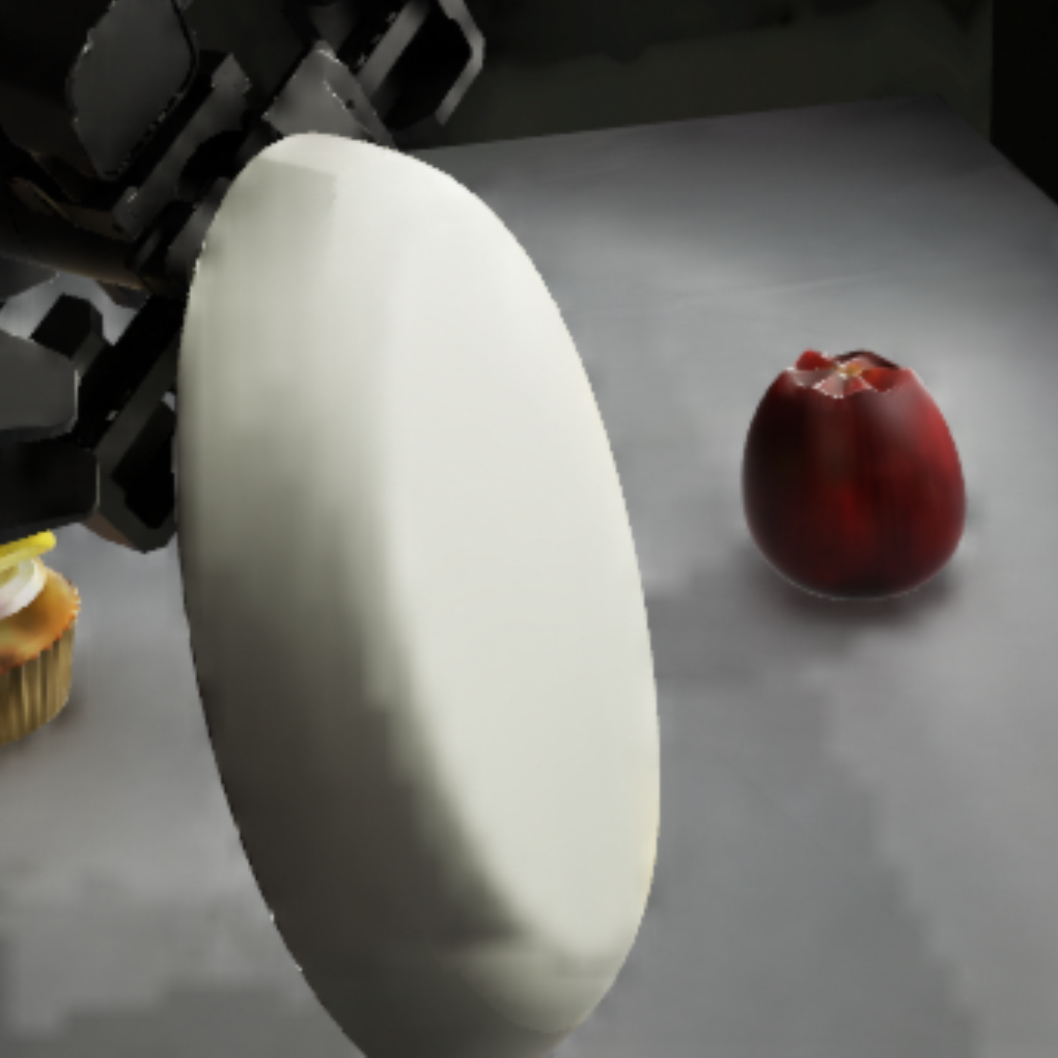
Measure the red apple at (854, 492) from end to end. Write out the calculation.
Physical size ≈ 8.4 cm
Opposite edges: (854, 352), (854, 600)
Size in pixels = 600 − 352 = 248 px
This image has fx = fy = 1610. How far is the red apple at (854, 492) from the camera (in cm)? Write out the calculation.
Distance from the camera = focal length × physical size / size in pixels = 1610 × 8.4 / 248 = 54.5 cm
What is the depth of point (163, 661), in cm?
56.9
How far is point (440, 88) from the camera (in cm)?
48.5
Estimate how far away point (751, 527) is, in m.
0.557
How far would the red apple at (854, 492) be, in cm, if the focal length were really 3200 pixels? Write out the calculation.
Distance from the camera = focal length × physical size / size in pixels = 3200 × 8.4 / 248 = 108.4 cm
